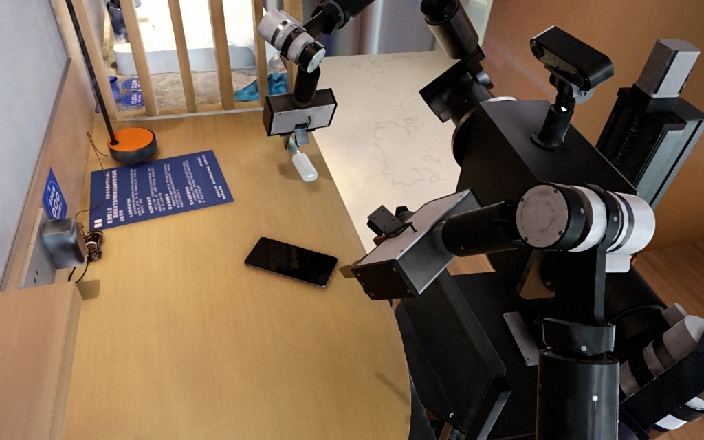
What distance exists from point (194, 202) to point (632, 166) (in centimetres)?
90.7

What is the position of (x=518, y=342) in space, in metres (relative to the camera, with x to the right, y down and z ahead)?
(0.466, 0.342, 1.376)

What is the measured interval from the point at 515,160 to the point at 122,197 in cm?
79.8

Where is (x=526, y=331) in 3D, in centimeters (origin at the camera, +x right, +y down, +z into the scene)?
(49.9, 32.0, 140.5)

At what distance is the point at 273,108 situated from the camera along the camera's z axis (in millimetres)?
973

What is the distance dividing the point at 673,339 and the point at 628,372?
8.0 cm

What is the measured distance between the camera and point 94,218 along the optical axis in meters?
0.980

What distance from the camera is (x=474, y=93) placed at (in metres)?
1.195

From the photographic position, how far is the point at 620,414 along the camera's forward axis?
65.7 centimetres

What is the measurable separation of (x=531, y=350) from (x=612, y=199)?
1065mm

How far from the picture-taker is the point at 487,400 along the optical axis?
2.528 feet

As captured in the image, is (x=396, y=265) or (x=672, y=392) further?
(x=672, y=392)

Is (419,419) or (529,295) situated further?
(419,419)

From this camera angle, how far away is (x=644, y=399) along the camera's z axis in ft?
2.133

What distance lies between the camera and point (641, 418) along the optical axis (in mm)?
656

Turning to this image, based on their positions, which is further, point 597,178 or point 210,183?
point 210,183

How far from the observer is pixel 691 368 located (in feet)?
1.991
